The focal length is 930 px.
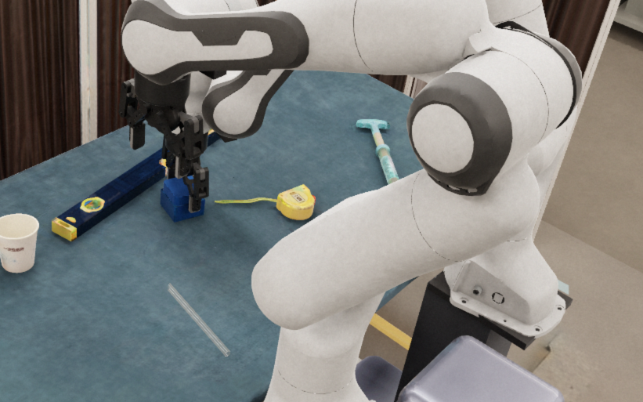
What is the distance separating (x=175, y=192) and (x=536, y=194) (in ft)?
2.909

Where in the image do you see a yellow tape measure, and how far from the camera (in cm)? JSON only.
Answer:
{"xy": [288, 204], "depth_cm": 175.0}

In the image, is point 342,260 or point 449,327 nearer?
point 342,260

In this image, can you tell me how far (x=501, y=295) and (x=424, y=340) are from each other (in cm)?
21.2

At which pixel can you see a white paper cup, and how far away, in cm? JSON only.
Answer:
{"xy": [19, 240], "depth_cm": 149.5}

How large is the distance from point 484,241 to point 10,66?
1.485m

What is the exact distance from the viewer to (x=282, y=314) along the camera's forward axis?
1069mm

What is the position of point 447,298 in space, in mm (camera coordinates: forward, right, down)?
(1640, 223, 172)

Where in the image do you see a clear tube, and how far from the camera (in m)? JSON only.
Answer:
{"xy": [196, 317], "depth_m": 1.502}

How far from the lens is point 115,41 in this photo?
2365 millimetres

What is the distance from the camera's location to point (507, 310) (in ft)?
5.253

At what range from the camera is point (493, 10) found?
4.495 ft

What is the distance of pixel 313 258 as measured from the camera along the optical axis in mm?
1057

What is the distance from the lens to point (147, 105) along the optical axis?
1.270 meters

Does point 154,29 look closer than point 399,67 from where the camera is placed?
No

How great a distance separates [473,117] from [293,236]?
339 millimetres

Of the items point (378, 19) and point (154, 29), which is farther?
point (154, 29)

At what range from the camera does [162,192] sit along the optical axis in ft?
5.647

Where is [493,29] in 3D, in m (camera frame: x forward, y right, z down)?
(0.929, 0.172, -0.171)

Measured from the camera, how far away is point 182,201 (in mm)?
1689
